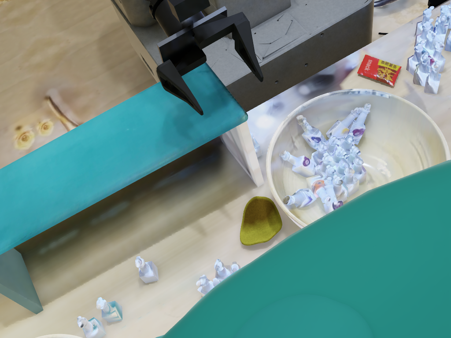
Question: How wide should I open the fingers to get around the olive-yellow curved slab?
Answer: 0.070 metres.

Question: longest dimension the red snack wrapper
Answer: 0.077 metres.

